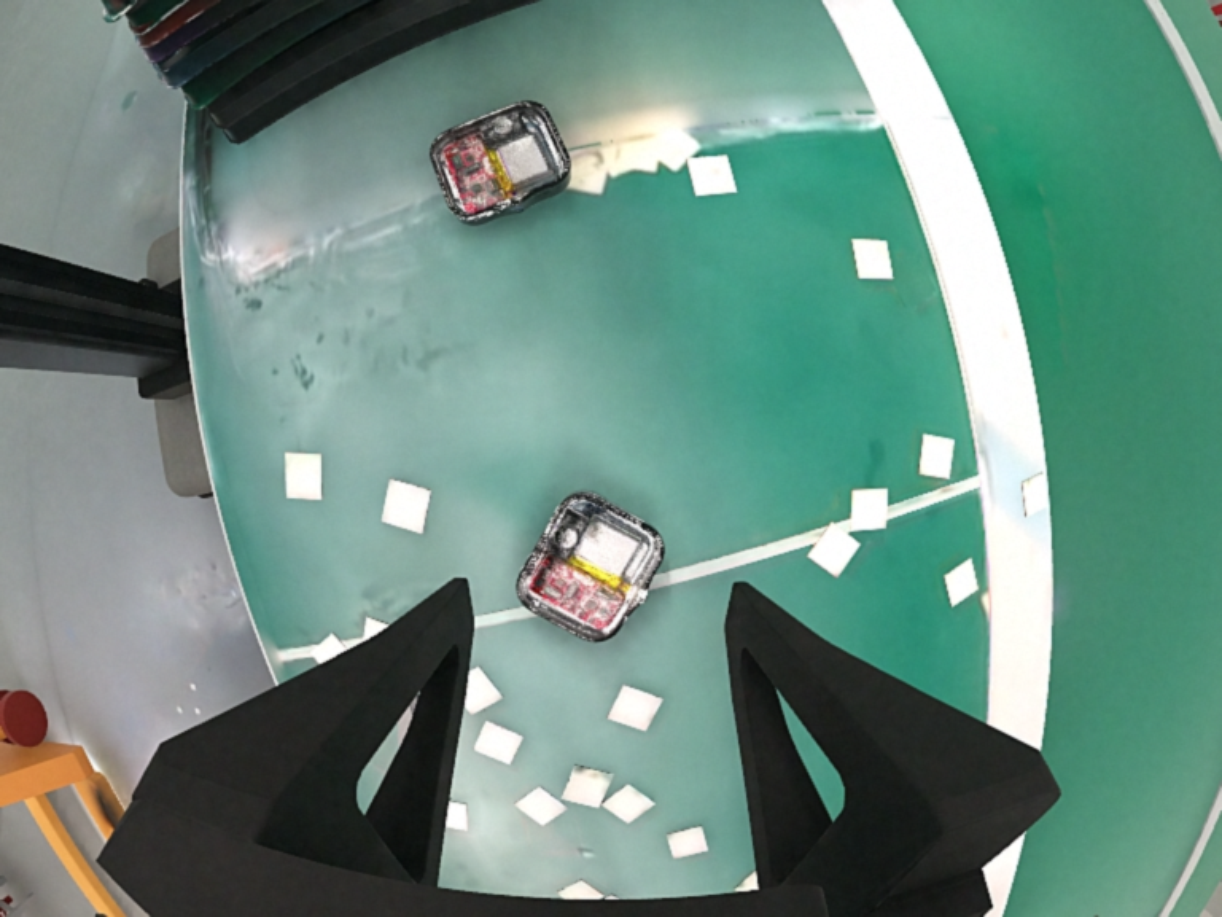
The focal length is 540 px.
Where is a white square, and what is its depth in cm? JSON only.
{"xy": [871, 502], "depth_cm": 18.2}
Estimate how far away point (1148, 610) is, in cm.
19.8
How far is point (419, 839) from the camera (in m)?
0.076
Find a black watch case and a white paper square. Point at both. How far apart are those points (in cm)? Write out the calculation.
Black watch case: pixel (591, 548), depth ≈ 17.6 cm
White paper square: pixel (621, 801), depth ≈ 18.7 cm
Offset across the image ≈ 10.8 cm
Depth offset = 18.7 - 17.6 = 1.1 cm
Straight-line distance = sqrt(offset across the image^2 + depth offset^2) = sqrt(10.8^2 + 1.1^2) = 10.9 cm
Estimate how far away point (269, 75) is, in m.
0.143
